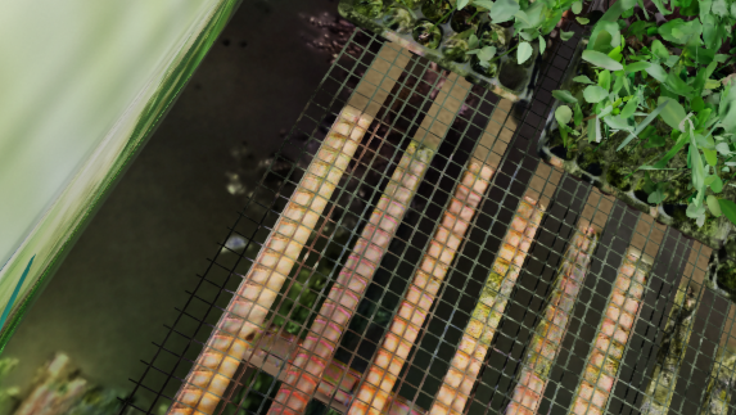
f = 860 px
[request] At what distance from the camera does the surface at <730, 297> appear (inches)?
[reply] 42.8 inches
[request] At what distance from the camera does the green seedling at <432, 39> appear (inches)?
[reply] 43.6 inches
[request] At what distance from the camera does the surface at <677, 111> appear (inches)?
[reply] 38.8 inches
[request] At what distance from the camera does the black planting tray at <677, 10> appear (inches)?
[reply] 49.4 inches
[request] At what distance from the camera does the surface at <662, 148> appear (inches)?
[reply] 44.8 inches
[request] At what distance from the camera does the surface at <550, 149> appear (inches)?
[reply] 43.3 inches
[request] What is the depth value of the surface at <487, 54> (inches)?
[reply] 43.0 inches
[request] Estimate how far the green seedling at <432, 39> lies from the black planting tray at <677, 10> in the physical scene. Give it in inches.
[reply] 16.1 inches
